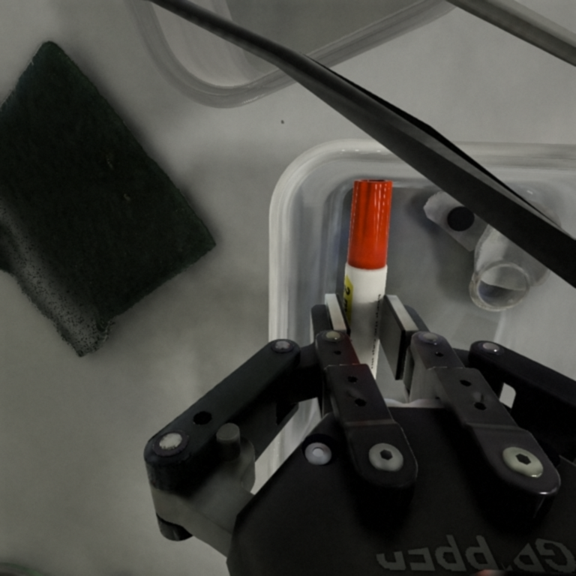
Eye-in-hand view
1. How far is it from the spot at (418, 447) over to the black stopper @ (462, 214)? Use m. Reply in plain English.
The distance is about 0.099 meters.
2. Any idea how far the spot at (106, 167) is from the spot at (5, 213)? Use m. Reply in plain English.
About 0.071 meters apart.
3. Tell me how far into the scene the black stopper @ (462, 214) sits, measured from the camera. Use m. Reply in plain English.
Roughly 0.140 meters from the viewpoint.
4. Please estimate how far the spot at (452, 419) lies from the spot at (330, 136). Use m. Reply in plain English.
0.121 meters or so.
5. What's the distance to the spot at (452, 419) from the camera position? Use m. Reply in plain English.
Roughly 0.084 meters.
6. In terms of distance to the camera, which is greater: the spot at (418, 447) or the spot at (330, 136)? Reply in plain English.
It would be the spot at (330, 136).
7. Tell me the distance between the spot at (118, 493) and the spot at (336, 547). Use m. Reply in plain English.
That's roughly 0.318 meters.
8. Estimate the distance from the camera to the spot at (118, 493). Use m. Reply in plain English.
Its depth is about 0.303 meters.
